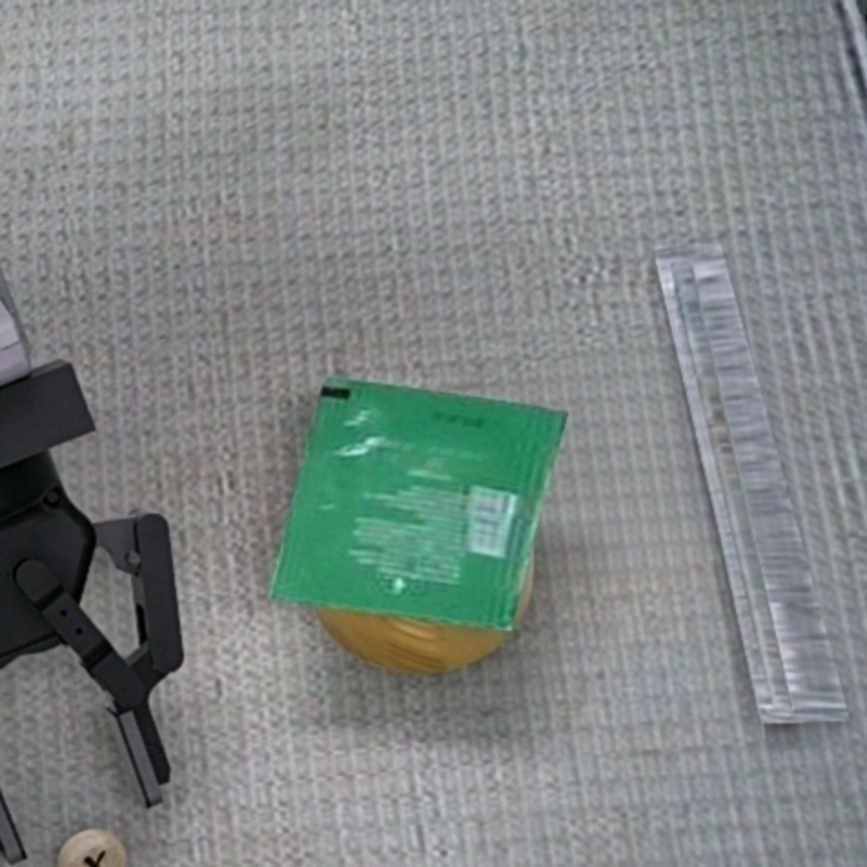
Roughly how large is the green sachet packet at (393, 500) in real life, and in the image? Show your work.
True size: about 9.1 cm
Opposite edges: (296, 486), (537, 521)
Apparent size = sqrt((537 - 296)^2 + (521 - 486)^2) = 244 px
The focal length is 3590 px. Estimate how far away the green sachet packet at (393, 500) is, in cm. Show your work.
Depth = focal length * true size / apparent size = 3590 * 9.1 / 244 = 133.9 cm
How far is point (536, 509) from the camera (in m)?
1.345
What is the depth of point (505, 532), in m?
1.340
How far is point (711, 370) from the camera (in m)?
1.426
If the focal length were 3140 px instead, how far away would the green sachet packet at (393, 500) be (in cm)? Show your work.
Depth = focal length * true size / apparent size = 3140 * 9.1 / 244 = 117.1 cm
